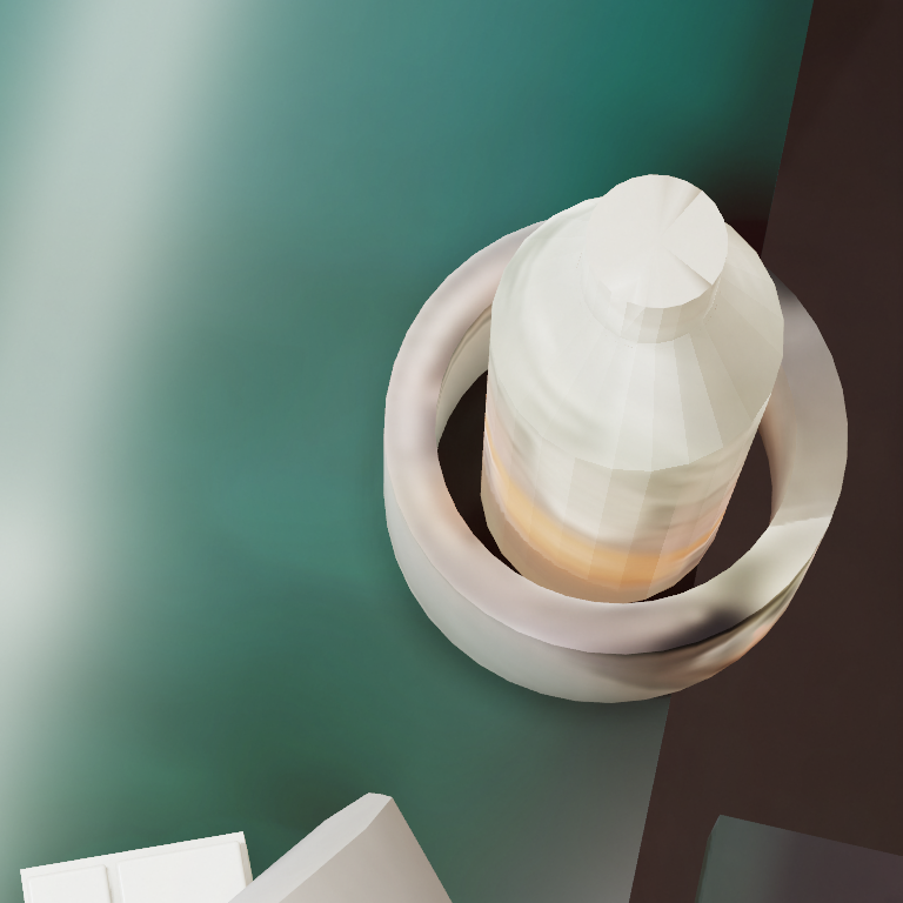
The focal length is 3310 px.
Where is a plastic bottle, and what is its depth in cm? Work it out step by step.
Pixel: (583, 515)
Endpoints: (487, 376), (756, 432)
Span in pixels = sqrt((756 - 487)**2 + (432 - 376)**2) = 275 px
Physical span ~ 5.4 cm
Depth = focal length * physical span / span in pixels = 3310 * 5.4 / 275 = 65.0 cm
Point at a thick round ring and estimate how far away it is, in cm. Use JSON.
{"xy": [637, 664], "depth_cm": 70.9}
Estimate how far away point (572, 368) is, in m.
0.630
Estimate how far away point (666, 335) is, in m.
0.615
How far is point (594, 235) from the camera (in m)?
0.603
